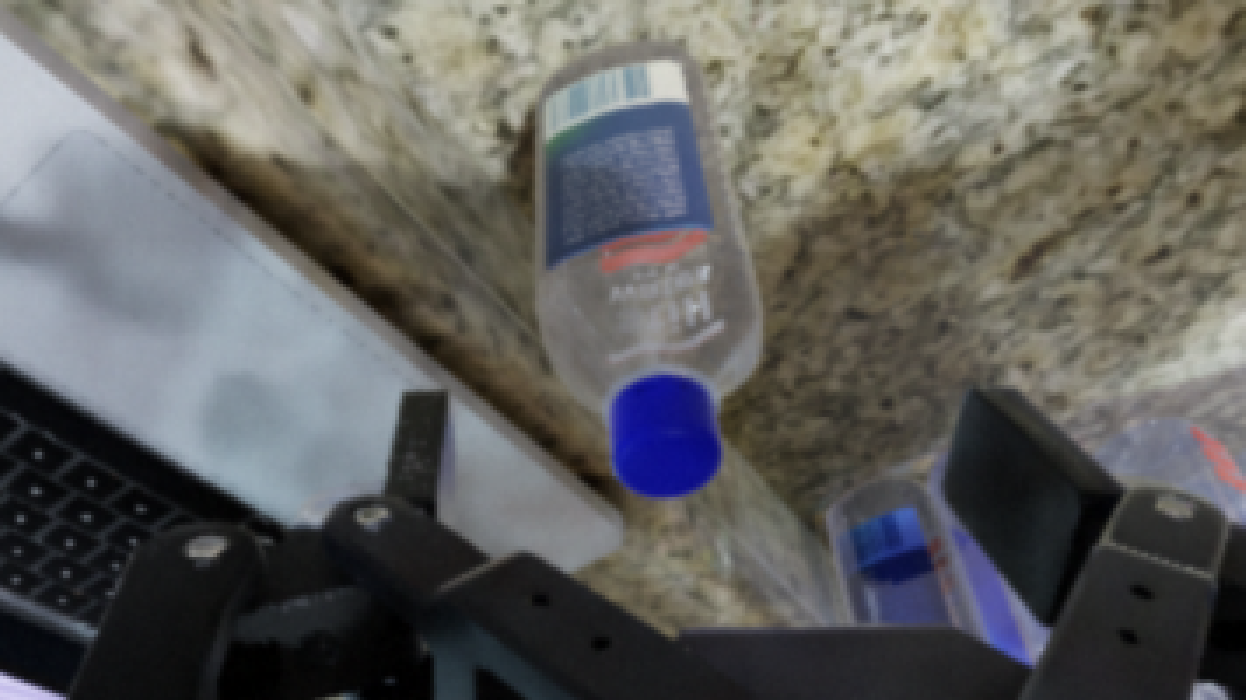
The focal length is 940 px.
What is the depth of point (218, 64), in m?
0.239
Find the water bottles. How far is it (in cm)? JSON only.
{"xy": [883, 537], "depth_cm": 50.3}
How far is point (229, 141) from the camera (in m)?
0.243
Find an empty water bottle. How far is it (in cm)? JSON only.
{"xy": [610, 246], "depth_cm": 25.8}
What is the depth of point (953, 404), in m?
0.489
